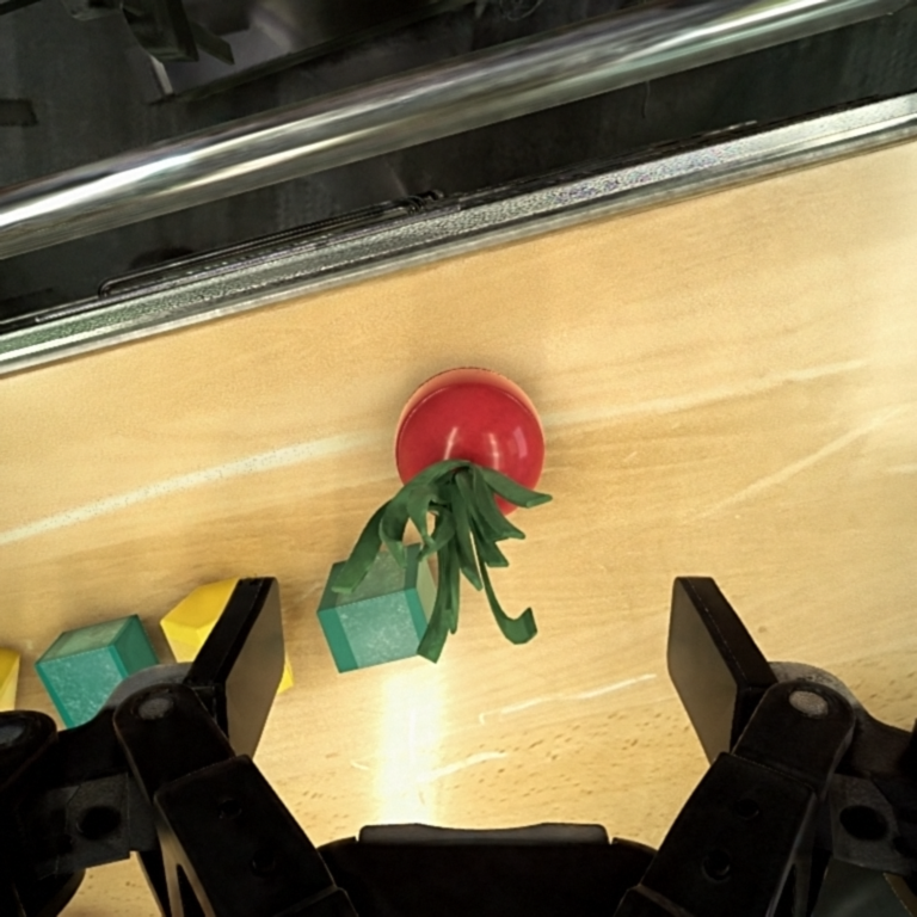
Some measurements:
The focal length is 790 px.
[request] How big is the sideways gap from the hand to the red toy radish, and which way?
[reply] From here, 3 mm to the right.
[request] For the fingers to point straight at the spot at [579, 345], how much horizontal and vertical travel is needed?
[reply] That's 41 mm to the right and 26 mm up.
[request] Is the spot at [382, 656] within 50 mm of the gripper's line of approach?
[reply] no
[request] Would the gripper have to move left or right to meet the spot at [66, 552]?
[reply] Left for the spot at [66, 552].
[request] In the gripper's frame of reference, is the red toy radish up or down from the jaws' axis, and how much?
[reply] Around 5 mm up, I think.
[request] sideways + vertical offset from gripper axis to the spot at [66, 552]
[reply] The sideways and vertical offset from the gripper's axis to the spot at [66, 552] is 160 mm to the left and 58 mm down.
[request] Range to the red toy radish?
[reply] About 223 mm from the camera.
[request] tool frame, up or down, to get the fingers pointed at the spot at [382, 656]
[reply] In gripper coordinates, pointing straight at the spot at [382, 656] requires the gripper to move down.
